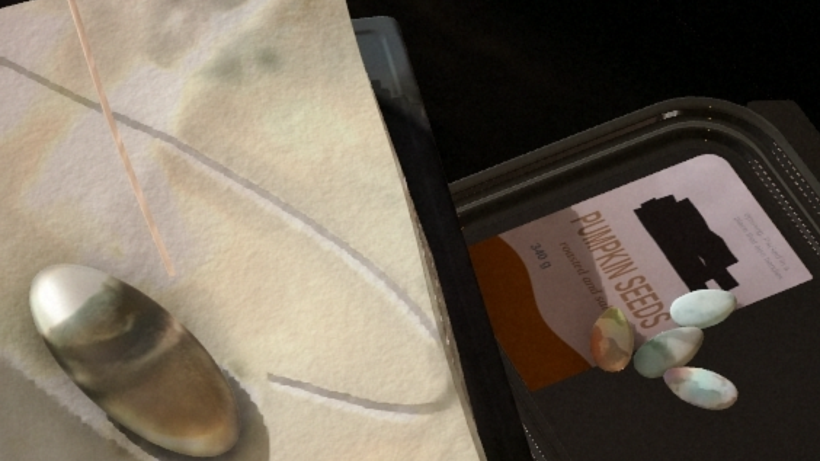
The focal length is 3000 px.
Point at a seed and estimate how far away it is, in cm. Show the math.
Location: (707, 391)
Edge pixels: (663, 375), (736, 399)
Size in the image = √((736 − 663)² + (399 − 375)²) = 77 px
Actual size ≈ 2.1 cm
Depth = focal length × actual size ÷ size in the image = 3000 × 2.1 ÷ 77 = 81.8 cm
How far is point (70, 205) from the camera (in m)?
0.740
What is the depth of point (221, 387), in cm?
70.5
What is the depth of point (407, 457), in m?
0.700
